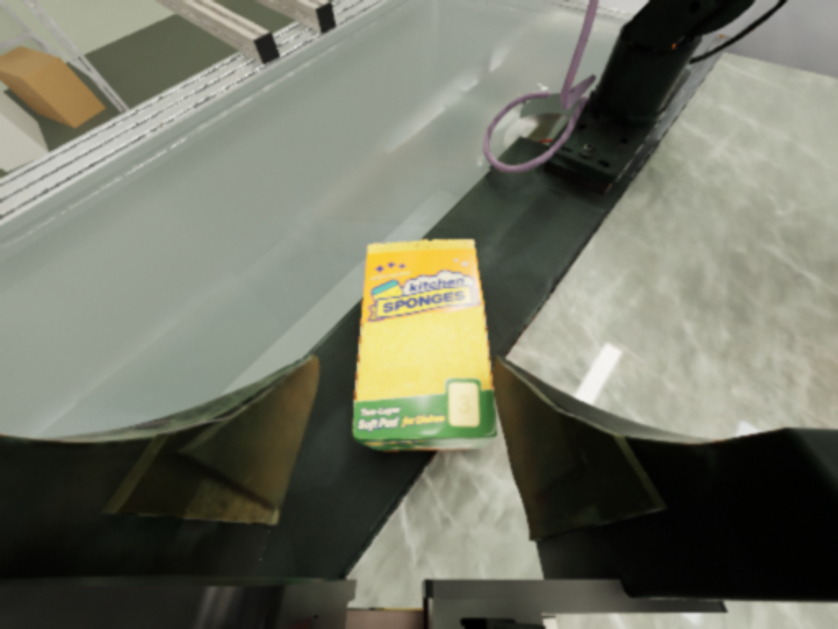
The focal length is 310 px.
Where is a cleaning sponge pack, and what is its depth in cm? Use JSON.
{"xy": [439, 392], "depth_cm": 15.6}
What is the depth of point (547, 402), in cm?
9.1
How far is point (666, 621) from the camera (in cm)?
16.1
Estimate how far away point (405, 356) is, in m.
0.164
